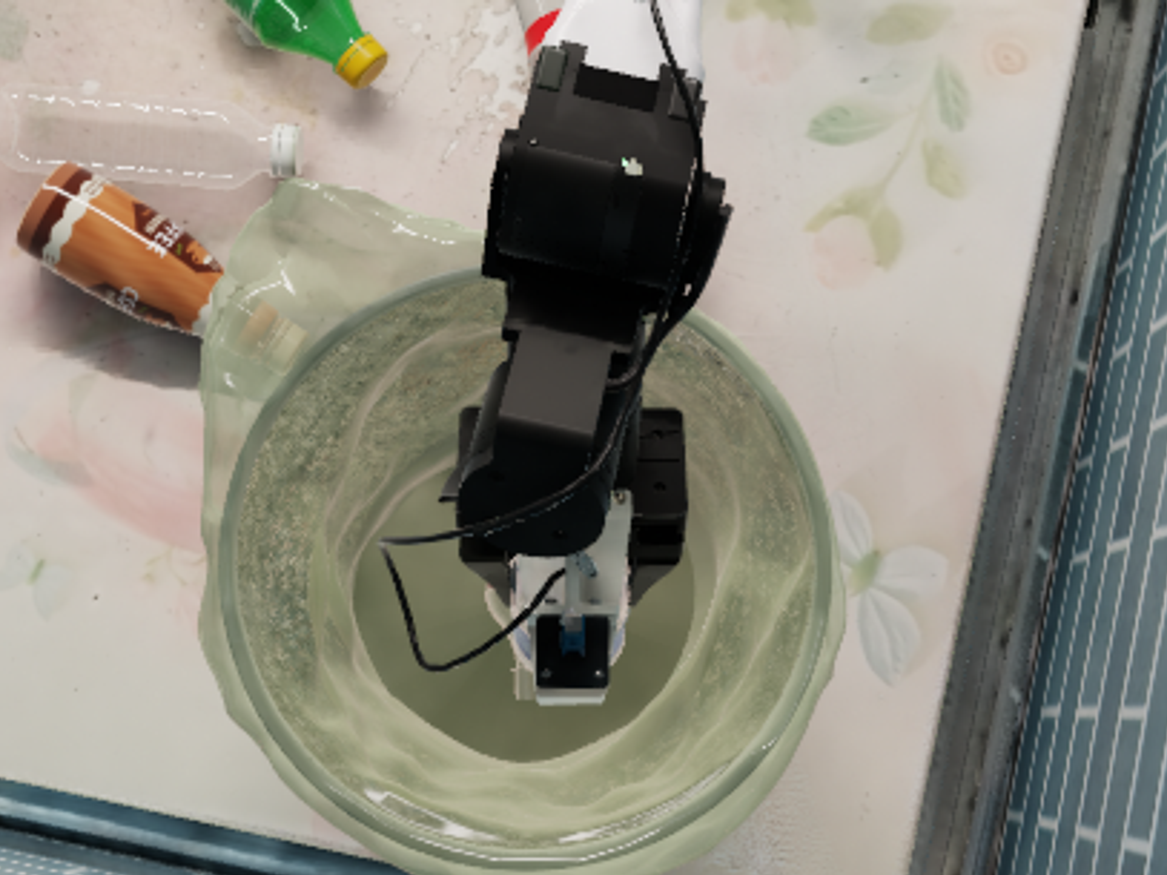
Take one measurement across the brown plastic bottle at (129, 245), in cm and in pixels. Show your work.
True size: about 5.7 cm
Edge pixels: (99, 297), (151, 210)
Size in the image = sqrt((151 - 99)^2 + (297 - 210)^2) = 101 px
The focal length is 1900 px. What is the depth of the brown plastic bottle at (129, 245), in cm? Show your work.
Distance from the camera = focal length * true size / size in the image = 1900 * 5.7 / 101 = 107.2 cm
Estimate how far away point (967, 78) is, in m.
1.15
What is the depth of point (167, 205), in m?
1.10
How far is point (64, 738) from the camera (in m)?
1.07
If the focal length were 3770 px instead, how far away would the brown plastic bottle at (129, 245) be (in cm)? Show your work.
Distance from the camera = focal length * true size / size in the image = 3770 * 5.7 / 101 = 212.8 cm
